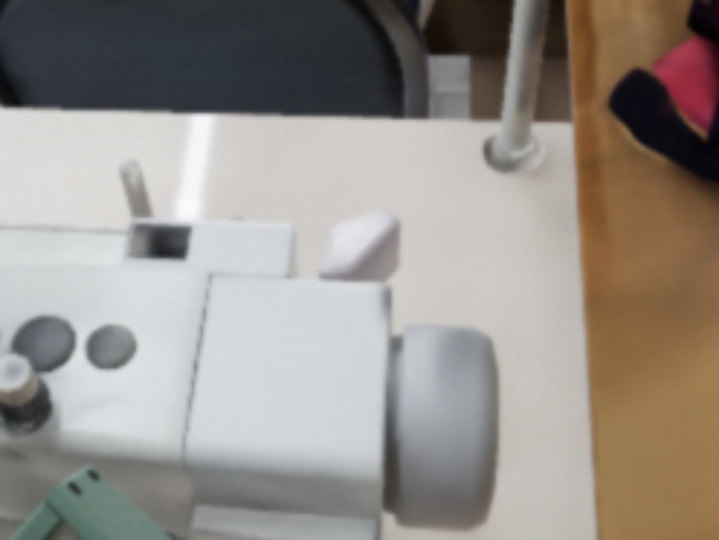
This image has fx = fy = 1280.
the spot at pixel 294,329 camera depth (inches): 22
the spot at pixel 389,245 depth (inches): 24
Distance (the spot at pixel 294,329, the spot at pixel 384,486) (inches): 3
